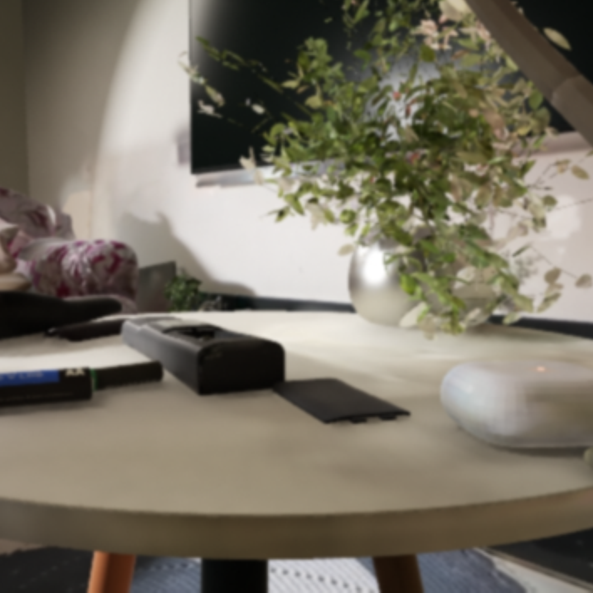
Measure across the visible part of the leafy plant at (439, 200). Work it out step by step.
Physical span: about 21.7 cm
Edges: (308, 38), (532, 313)
Apparent span = sqrt((532 - 308)^2 + (313 - 38)^2) = 355 px
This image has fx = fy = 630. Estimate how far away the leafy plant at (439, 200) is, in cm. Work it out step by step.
Distance from the camera = focal length * physical span / apparent span = 630 * 21.7 / 355 = 38.5 cm
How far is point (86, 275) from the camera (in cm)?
192.8
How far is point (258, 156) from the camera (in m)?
2.086
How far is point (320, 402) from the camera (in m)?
0.241
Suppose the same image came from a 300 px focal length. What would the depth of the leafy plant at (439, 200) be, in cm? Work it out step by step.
Distance from the camera = focal length * physical span / apparent span = 300 * 21.7 / 355 = 18.3 cm
